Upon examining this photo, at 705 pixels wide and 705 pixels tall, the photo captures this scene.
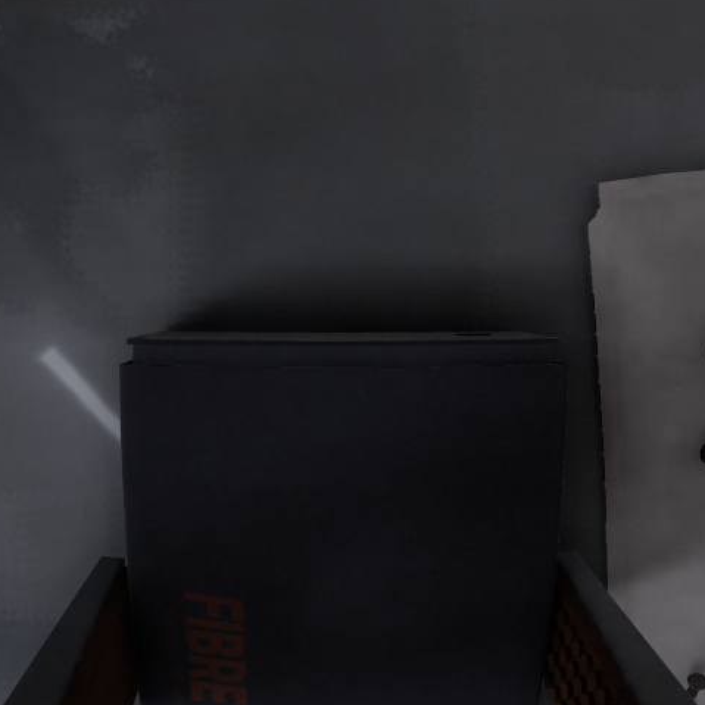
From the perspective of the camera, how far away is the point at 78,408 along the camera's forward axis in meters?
0.127

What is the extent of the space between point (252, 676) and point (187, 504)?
33 millimetres

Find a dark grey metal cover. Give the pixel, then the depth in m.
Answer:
(402, 636), 0.106 m

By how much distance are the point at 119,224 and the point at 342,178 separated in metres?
0.044

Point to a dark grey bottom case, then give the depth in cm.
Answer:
(368,349), 10.3 cm

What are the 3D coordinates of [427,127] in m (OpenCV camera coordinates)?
(0.015, -0.043, 0.126)

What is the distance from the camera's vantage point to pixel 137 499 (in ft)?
0.335

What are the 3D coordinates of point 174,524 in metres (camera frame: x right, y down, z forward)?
(-0.028, 0.028, 0.103)

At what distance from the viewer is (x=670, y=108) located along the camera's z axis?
129mm

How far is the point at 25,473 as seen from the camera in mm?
127

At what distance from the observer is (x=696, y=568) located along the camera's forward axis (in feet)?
0.443

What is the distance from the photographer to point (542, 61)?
12.6 cm

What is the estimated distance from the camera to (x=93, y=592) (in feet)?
0.340

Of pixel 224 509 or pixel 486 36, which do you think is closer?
pixel 224 509

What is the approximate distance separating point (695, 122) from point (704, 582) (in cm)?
10.2

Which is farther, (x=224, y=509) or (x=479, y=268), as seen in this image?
(x=479, y=268)

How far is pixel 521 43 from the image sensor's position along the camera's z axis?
0.126 metres
